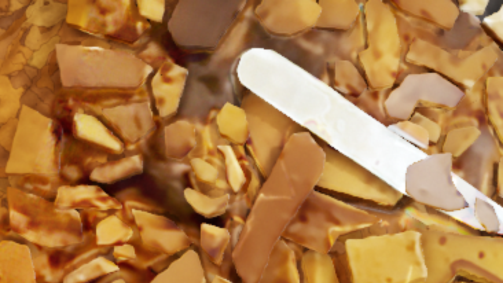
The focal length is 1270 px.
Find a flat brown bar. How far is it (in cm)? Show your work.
Pixel: (303, 177)
Edge pixels: (238, 275), (313, 140)
Apparent span = √((313 − 238)² + (275 − 140)²) = 154 px
True span ≈ 10.7 cm
Distance = focal length × true span ÷ apparent span = 1270 × 10.7 ÷ 154 = 88.2 cm
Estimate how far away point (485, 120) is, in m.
0.931
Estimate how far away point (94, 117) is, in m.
0.887
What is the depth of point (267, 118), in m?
0.897
